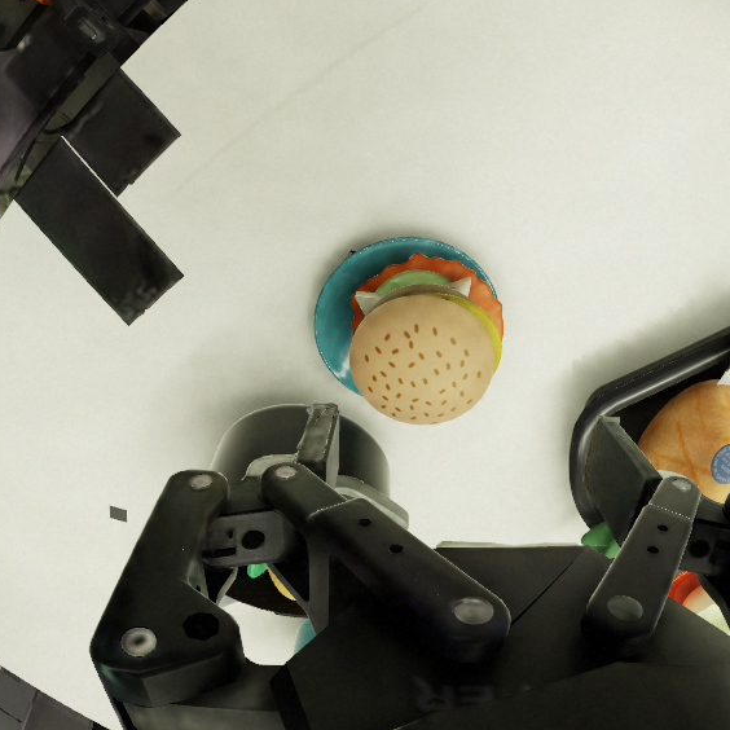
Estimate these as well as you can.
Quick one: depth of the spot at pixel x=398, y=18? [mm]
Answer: About 216 mm.
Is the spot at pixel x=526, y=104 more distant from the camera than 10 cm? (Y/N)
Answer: Y
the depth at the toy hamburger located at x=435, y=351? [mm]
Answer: I'd estimate 225 mm.
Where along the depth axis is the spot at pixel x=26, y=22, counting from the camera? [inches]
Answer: 9.2 in from the camera.
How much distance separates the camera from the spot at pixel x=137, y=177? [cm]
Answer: Roughly 25.4 cm from the viewpoint.
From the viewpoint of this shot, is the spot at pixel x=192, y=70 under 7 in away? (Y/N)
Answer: N
